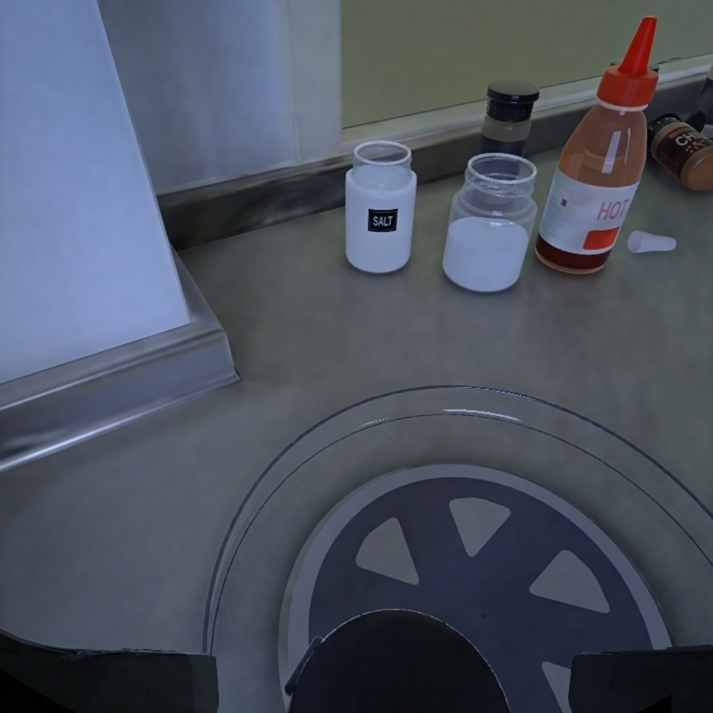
> For a 2cm opening, is the red capped sauce bottle at pixel [580, 184] narrow enough?
no
> how long is the red capped sauce bottle at pixel [580, 184]
roughly 11.6cm
> what is distance of the spice jar at pixel [695, 161] to the camera
roughly 48.6cm
